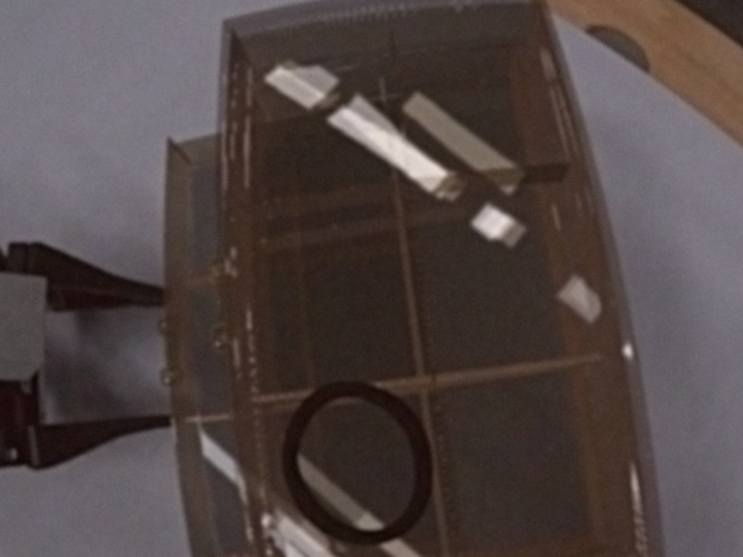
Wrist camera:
width across the black ring:
0.044 metres
camera-to-black ring distance:
0.151 metres
